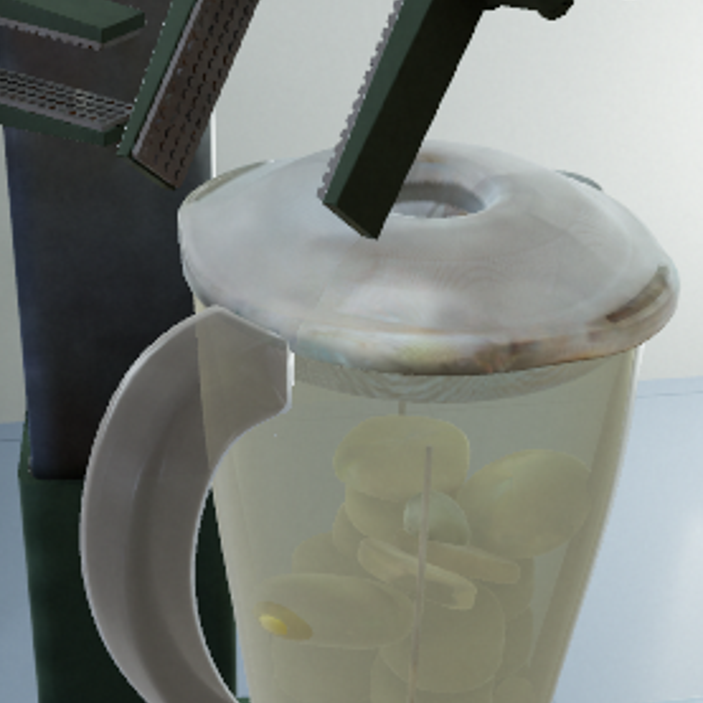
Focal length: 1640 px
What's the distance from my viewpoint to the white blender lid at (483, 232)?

473 mm.

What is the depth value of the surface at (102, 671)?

1198 mm.

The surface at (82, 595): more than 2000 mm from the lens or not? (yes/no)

No.

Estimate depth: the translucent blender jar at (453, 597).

491 mm.

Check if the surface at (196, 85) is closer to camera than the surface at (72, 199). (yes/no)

Yes.

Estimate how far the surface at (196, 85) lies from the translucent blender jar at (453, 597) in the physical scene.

168 mm.

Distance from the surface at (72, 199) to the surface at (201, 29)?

579 mm.

